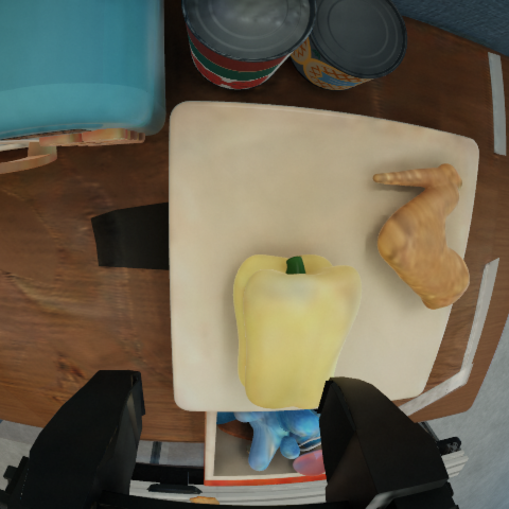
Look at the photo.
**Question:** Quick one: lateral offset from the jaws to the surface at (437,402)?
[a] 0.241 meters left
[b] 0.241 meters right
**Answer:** b

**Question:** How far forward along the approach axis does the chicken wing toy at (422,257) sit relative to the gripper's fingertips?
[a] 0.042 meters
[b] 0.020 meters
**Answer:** a

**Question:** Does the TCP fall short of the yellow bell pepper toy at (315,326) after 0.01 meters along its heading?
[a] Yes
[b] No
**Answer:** a

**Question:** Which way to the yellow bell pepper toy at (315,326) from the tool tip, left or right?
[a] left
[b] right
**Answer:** b

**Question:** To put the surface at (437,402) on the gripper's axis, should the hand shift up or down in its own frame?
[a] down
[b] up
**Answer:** a

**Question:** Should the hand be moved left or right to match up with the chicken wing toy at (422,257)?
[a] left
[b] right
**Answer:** b

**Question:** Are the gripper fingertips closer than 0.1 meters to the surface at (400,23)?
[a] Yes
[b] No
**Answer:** b

